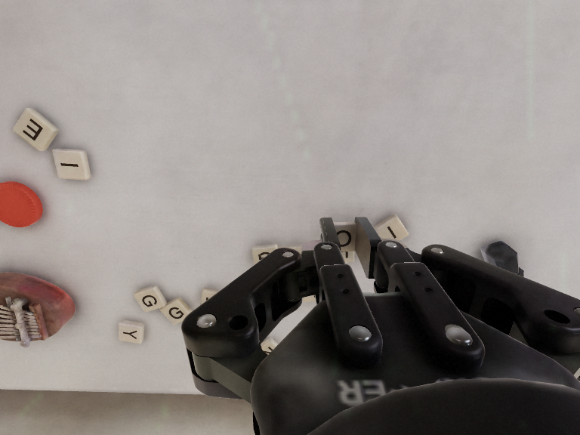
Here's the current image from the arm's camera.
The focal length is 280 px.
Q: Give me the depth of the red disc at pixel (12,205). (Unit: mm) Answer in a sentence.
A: In this image, the depth of the red disc at pixel (12,205) is roughly 189 millimetres.
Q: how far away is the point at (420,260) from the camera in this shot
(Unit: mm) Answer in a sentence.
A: The range from the camera to the point at (420,260) is 124 millimetres.
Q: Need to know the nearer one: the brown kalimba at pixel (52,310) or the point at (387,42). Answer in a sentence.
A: Between the point at (387,42) and the brown kalimba at pixel (52,310), the nearer to the camera turns out to be the point at (387,42).
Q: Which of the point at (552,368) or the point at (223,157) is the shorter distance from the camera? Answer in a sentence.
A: The point at (552,368) and the point at (223,157) differ in depth, and the closer of them is the point at (552,368).
